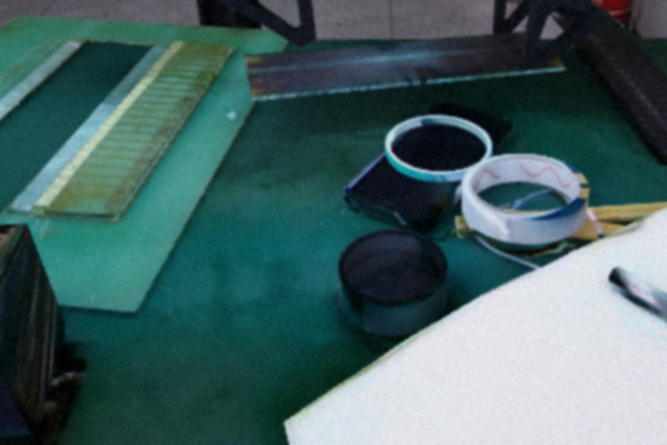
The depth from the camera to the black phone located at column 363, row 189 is 54.7 cm.
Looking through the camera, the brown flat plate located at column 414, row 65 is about 64.3 cm away.
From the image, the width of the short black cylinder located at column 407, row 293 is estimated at 6.3 cm.
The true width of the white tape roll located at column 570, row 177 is 8.5 cm.
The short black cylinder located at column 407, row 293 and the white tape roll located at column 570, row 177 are 15.6 cm apart.
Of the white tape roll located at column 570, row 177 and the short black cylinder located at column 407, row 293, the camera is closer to the short black cylinder.
